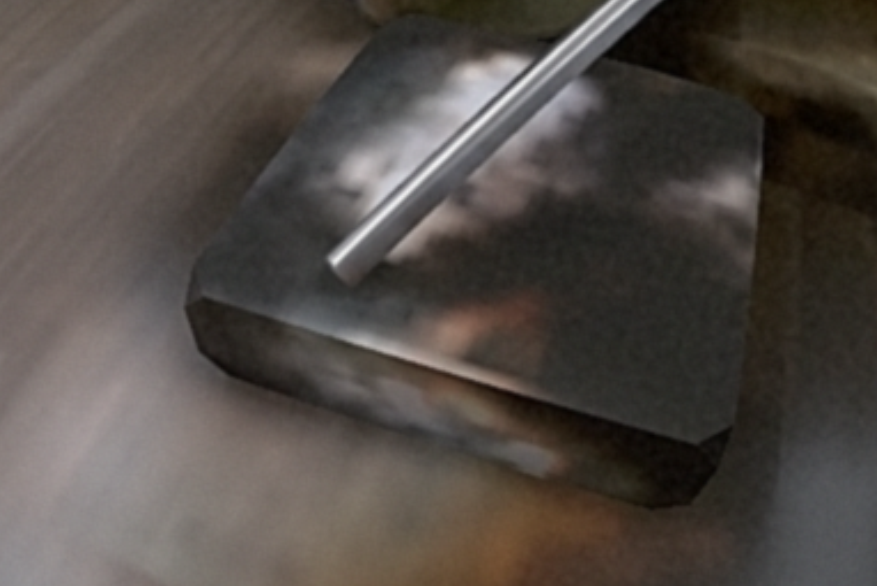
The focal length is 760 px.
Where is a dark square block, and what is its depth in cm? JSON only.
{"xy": [545, 235], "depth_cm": 9.9}
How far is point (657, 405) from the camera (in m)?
0.08
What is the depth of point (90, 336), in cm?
11.0
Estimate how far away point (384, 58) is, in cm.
12.4
